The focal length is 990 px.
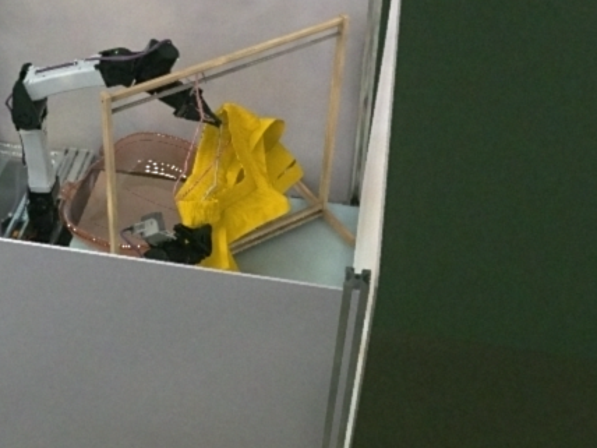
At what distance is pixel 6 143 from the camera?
8.952 feet

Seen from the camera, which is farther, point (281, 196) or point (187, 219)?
point (281, 196)

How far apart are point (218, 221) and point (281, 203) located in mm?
172

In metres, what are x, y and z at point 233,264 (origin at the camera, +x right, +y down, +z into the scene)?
(-0.150, 0.094, 2.306)

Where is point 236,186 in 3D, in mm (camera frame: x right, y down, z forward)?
(-136, -82, 2176)

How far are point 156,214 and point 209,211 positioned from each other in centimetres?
15.6

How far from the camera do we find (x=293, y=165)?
7.926 feet

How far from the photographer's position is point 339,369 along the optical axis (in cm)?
124.7

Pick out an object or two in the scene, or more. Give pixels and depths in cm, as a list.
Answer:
- wooden clothes rack (320, 208): 257.4 cm

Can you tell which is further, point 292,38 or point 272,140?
point 272,140

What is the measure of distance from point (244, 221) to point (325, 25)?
18.49 inches

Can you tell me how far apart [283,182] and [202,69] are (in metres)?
0.49

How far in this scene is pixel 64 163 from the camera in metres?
2.68

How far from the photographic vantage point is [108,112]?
6.335 feet

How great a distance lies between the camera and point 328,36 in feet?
7.22

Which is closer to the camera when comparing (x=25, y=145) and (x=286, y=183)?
(x=25, y=145)

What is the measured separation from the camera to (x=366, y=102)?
244.9 centimetres

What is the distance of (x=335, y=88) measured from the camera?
2320 millimetres
